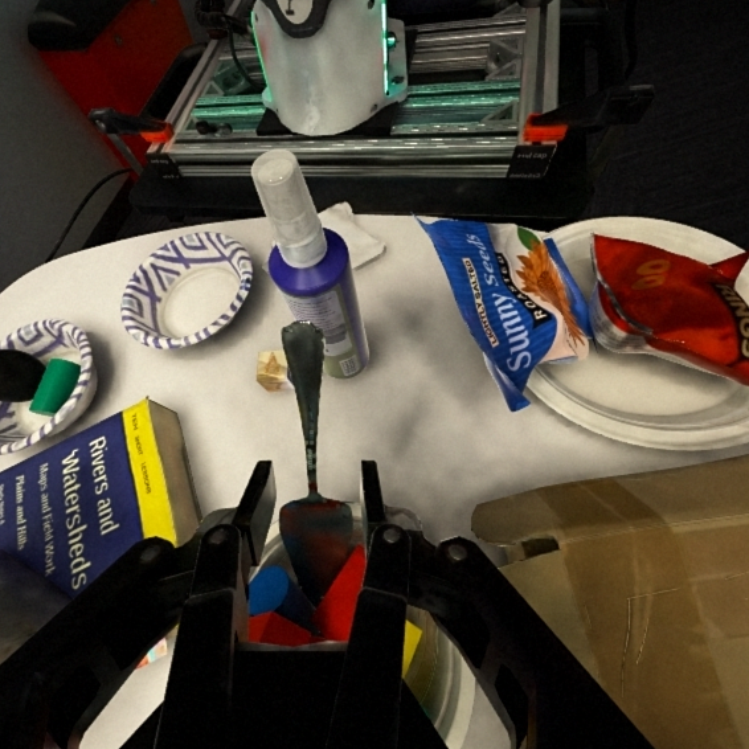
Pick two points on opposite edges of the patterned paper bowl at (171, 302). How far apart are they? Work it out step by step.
Real size: about 14.9 cm
Edge pixels: (137, 341), (237, 240)
Apparent size = sqrt((237 - 137)^2 + (341 - 240)^2) = 142 px
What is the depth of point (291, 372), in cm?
15.3
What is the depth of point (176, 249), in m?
0.37
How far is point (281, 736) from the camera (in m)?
0.06
